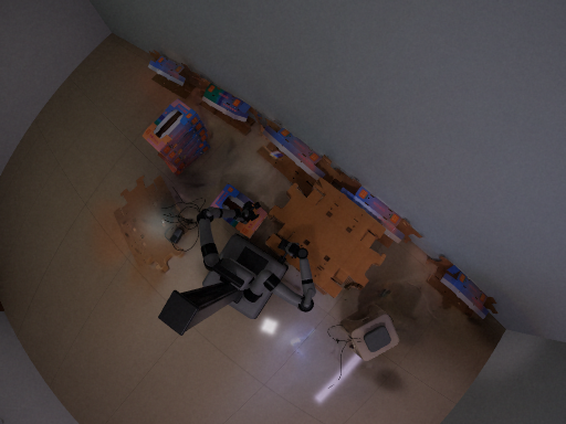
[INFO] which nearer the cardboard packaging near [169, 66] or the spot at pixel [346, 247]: The spot at pixel [346, 247].
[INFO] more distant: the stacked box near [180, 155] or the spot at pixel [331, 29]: The stacked box near [180, 155].
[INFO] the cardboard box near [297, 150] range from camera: 1.95 m.
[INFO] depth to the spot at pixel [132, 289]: 2.02 m.
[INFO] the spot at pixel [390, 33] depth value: 0.69 m.
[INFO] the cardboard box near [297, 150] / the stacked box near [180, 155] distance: 0.92 m.
